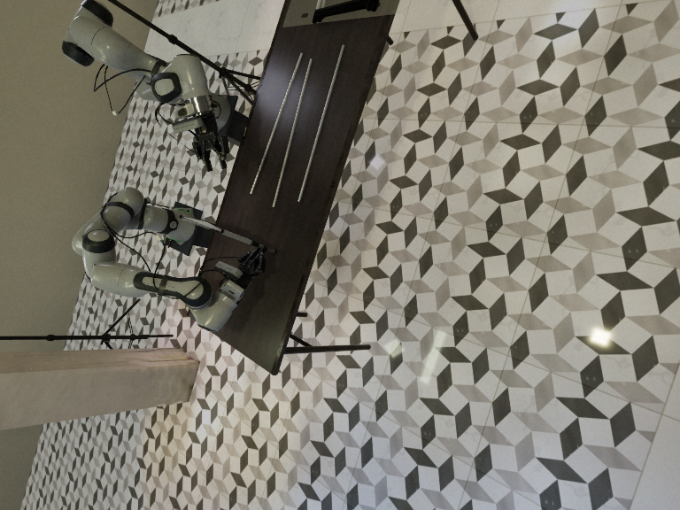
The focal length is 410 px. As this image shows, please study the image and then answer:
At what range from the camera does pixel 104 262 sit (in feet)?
4.32

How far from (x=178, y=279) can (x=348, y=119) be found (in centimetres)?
81.6

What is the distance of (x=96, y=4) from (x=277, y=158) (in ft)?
2.60

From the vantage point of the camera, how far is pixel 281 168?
5.326 ft

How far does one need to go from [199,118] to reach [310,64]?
625 millimetres

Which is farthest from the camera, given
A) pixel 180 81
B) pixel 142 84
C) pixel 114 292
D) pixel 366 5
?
pixel 142 84

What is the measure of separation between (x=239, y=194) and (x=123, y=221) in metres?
0.49

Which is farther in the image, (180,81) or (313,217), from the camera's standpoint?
(313,217)

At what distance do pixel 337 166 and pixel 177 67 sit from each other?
61.3 centimetres

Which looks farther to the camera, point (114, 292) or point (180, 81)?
point (114, 292)

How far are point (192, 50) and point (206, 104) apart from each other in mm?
1457

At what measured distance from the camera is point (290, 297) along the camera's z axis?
4.904 ft

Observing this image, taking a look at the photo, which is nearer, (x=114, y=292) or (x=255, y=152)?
(x=114, y=292)

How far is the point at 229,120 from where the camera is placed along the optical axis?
6.085 ft

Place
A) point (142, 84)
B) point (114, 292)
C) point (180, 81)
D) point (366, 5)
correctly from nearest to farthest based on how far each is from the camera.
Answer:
point (180, 81), point (114, 292), point (366, 5), point (142, 84)

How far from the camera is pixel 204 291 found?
127.6 centimetres

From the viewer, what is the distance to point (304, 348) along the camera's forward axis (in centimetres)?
168.8

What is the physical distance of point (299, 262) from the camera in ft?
4.91

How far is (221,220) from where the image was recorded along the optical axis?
5.842 ft

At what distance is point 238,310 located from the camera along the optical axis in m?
1.64

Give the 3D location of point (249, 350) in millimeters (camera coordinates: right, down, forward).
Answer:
(-357, 375, 1570)

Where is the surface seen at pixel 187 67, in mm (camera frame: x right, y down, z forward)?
(-463, -569, 1192)

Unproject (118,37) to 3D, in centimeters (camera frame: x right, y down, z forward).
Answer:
(-69.7, -68.6, 121.3)
